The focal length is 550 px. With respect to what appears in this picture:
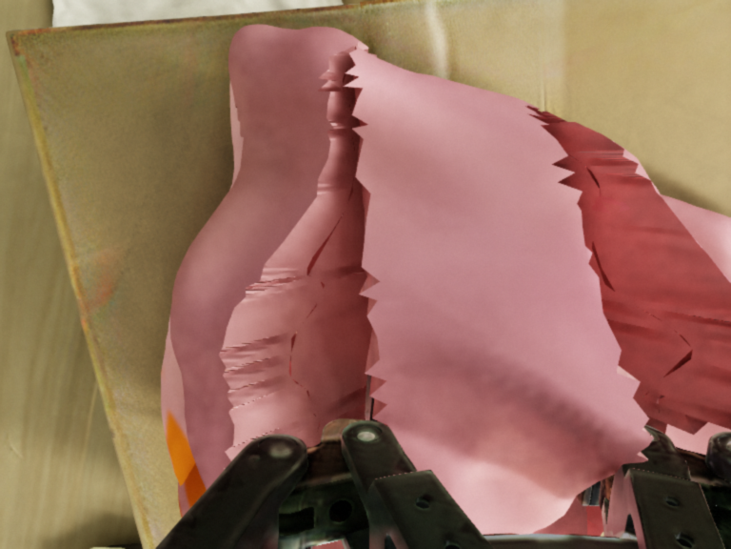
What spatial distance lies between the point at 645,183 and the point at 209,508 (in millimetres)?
127

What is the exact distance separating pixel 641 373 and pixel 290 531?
4.01 inches

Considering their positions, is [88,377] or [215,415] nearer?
[215,415]

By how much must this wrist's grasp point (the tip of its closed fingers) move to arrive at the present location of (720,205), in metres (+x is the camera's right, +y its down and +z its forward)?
(0.113, -0.065, 0.050)

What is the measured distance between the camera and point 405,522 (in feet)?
0.28

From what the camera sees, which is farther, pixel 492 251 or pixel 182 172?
pixel 182 172

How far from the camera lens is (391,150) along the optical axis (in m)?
0.15

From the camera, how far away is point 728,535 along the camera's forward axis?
0.12m

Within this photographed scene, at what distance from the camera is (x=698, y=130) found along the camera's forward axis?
214mm

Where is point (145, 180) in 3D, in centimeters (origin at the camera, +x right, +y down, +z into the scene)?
(-9.1, -3.9, 22.5)

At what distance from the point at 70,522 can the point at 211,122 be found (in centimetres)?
53.8

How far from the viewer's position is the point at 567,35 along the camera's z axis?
8.15 inches

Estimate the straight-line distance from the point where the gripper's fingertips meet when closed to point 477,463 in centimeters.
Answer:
4.9

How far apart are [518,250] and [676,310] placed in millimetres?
47

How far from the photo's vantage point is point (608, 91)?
212 millimetres

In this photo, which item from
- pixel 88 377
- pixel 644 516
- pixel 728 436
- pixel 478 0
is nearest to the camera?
pixel 644 516

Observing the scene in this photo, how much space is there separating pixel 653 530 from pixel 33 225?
544 mm

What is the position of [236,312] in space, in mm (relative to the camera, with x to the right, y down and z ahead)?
(-33, 10, 139)

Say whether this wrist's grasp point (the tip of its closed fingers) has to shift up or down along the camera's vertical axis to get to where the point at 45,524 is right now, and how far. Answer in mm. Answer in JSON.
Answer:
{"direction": "down", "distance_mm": 225}

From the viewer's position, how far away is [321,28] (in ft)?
0.52

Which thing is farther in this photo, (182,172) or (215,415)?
(182,172)

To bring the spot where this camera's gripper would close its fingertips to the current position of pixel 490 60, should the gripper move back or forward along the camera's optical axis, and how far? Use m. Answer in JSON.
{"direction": "forward", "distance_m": 0.039}

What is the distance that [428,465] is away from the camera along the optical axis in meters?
0.12

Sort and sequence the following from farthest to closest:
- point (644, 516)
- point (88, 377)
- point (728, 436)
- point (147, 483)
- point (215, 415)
point (88, 377), point (147, 483), point (215, 415), point (728, 436), point (644, 516)

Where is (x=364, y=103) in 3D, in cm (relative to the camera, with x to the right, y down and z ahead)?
(0.0, -4.6, 14.7)

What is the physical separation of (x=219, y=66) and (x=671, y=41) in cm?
17.3

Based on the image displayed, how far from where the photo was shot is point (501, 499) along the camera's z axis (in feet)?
0.42
